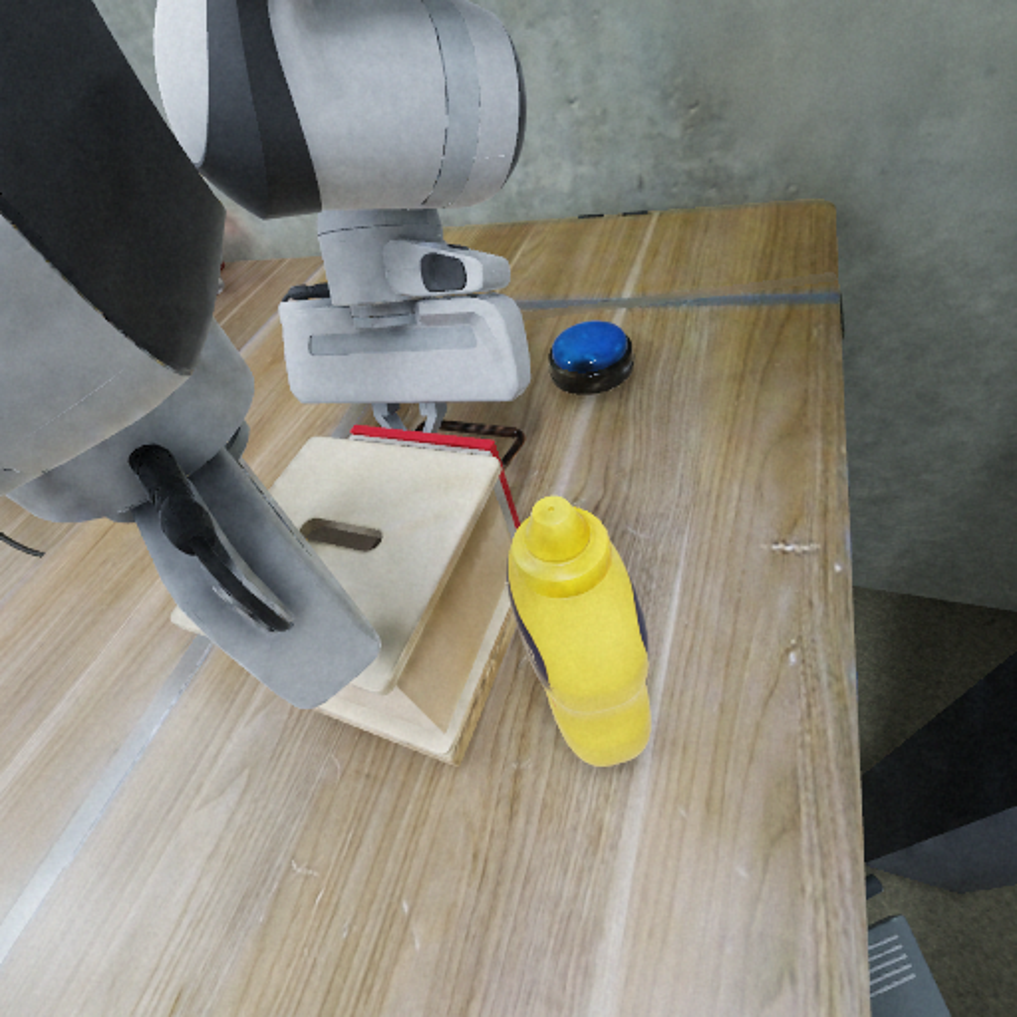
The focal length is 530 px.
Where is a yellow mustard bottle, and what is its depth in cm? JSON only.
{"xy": [602, 636], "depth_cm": 21.5}
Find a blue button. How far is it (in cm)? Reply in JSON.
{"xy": [604, 354], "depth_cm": 50.6}
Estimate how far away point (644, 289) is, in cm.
63.0
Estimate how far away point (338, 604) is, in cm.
17.2
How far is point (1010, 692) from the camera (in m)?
0.566
